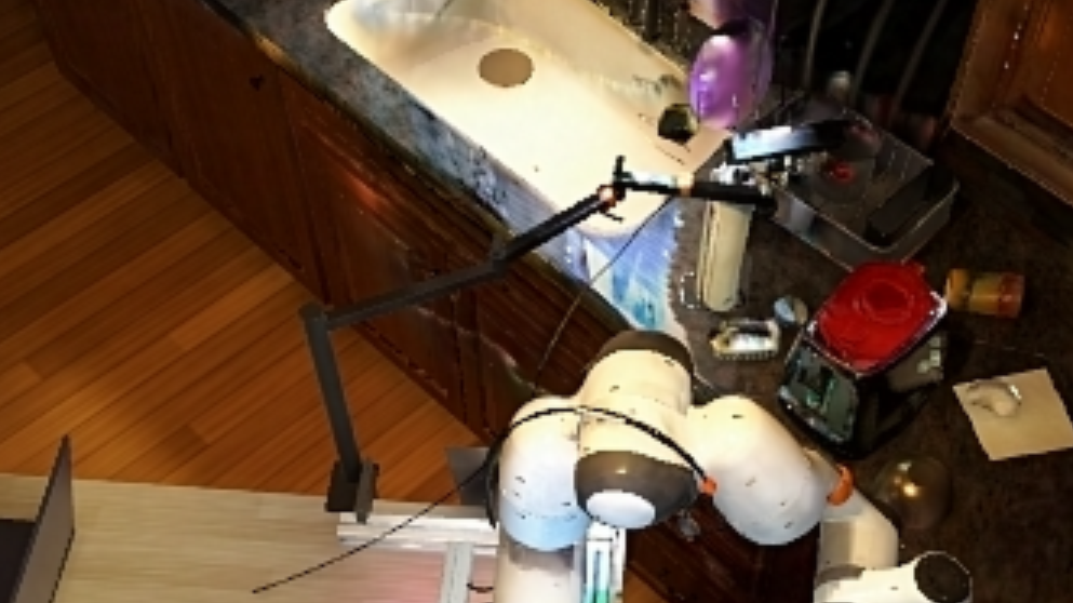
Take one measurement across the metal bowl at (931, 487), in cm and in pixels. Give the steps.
Actual size ≈ 11.8 cm
Edges: (888, 460), (946, 518)
Size in the image = √((946 - 888)² + (518 - 460)²) = 82 px
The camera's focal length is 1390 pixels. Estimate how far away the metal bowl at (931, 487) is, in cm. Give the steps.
Depth = focal length · actual size / size in the image = 1390 · 11.8 / 82 = 200.0 cm
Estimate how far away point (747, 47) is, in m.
2.24
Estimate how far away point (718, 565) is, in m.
2.58
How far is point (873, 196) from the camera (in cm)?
234.6
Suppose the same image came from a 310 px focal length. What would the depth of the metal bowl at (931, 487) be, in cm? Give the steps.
Depth = focal length · actual size / size in the image = 310 · 11.8 / 82 = 44.6 cm
